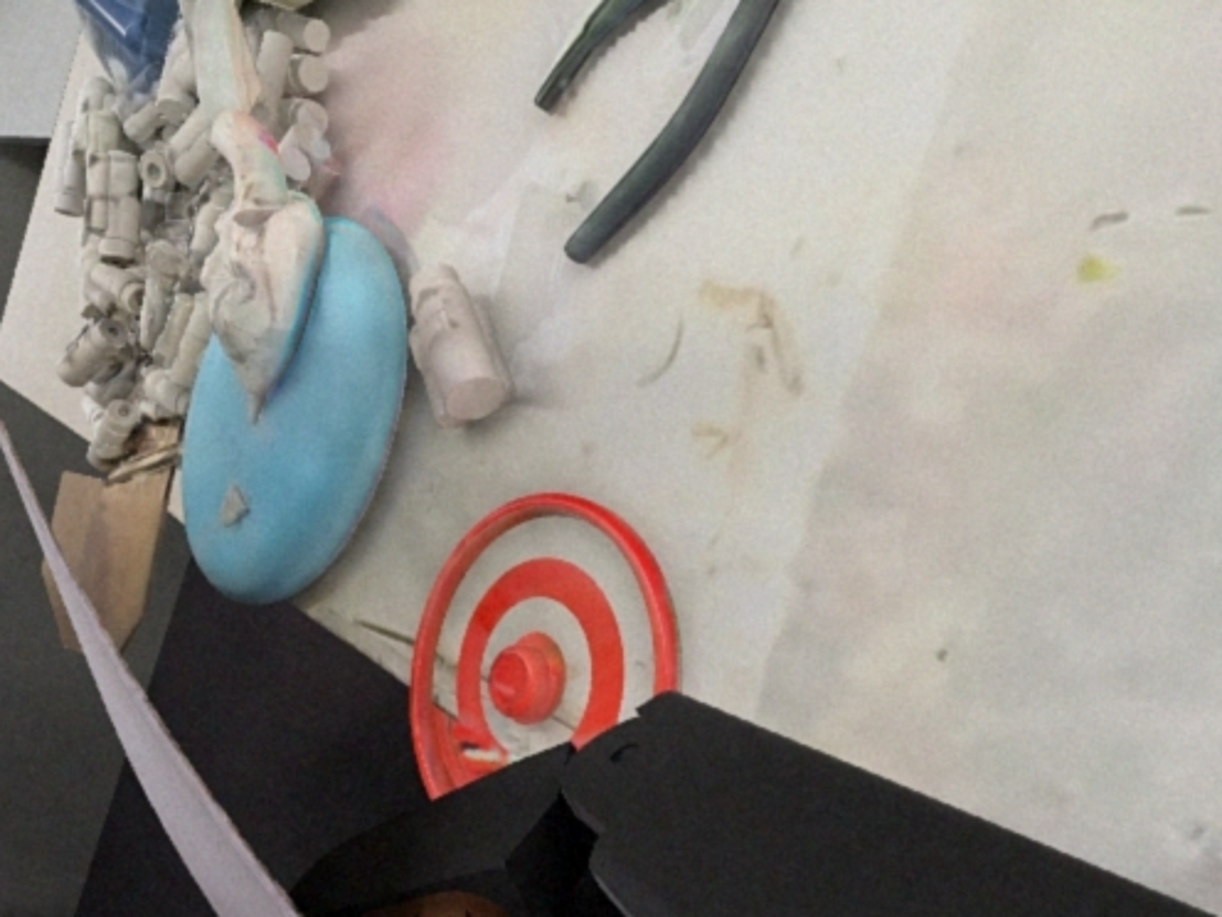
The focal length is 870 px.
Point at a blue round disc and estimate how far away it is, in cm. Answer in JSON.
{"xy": [316, 427], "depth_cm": 35.6}
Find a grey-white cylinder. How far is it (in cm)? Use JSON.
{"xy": [158, 287], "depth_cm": 47.6}
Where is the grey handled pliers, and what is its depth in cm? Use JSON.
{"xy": [757, 1], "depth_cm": 24.0}
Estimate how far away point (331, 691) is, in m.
1.77
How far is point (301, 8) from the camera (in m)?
0.52
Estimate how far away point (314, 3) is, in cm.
50.4
